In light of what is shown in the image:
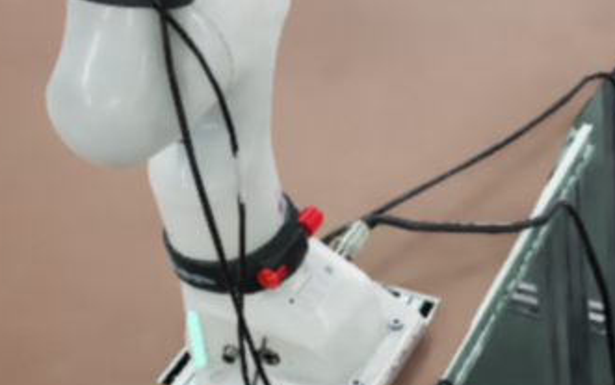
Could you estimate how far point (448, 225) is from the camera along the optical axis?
1228 millimetres

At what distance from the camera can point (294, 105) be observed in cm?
151.9

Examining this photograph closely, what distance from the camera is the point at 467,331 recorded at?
1173 millimetres

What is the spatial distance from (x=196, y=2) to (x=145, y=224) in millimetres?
483

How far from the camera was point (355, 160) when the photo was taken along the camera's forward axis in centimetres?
141.0

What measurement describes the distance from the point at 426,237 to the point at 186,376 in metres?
0.293

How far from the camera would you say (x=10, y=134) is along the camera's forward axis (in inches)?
62.16

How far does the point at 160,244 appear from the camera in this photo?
135.9 cm

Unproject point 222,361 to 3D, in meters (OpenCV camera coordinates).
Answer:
(-0.080, 0.160, 1.152)

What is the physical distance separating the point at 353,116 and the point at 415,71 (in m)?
0.114

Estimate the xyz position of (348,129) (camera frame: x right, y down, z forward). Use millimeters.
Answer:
(50, -77, 1460)

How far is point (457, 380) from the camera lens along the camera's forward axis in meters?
1.167

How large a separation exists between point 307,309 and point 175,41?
0.304m

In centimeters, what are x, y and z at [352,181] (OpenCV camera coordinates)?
(5.2, -1.3, 138.2)

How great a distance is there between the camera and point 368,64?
156.0 cm

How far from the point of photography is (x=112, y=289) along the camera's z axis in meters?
1.317
